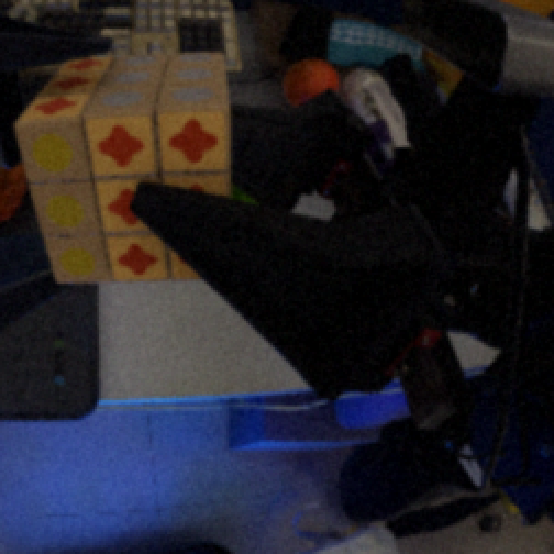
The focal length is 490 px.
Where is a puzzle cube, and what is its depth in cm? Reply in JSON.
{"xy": [113, 108], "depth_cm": 12.1}
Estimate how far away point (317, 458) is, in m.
1.185
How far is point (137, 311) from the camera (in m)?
0.498
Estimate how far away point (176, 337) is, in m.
0.494
